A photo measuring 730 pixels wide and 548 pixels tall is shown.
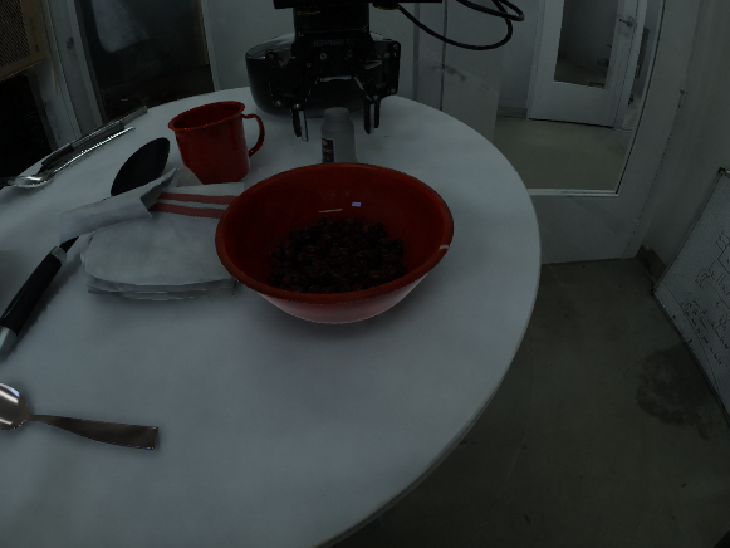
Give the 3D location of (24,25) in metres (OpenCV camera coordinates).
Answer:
(-0.863, -0.625, 0.522)

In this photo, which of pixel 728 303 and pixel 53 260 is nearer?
pixel 53 260

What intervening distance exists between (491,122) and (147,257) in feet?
3.240

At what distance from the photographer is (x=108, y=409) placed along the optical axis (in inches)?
7.78

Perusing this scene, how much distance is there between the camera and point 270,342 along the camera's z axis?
9.60 inches

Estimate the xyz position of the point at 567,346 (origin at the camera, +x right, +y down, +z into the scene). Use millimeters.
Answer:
(657, 237, 1093)

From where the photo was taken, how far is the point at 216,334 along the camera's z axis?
0.248 meters

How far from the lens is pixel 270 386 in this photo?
219 millimetres

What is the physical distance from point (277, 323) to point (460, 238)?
0.174m

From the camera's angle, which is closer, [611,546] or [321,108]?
[321,108]

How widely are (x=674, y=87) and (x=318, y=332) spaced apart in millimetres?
1425

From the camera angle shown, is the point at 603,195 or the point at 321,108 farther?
the point at 603,195

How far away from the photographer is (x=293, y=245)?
28.6 cm

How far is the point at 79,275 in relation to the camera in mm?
294

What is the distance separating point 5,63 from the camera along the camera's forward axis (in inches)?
19.56

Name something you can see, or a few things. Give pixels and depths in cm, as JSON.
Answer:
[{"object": "red bowl", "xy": [240, 254], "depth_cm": 26.1}, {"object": "white towel", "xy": [160, 234], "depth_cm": 27.2}, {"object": "pepper shaker", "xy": [332, 140], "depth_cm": 38.7}, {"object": "black serving spoon", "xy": [44, 273], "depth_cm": 26.3}]

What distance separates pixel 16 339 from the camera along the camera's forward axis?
0.761ft

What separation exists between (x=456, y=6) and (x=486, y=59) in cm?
16.6
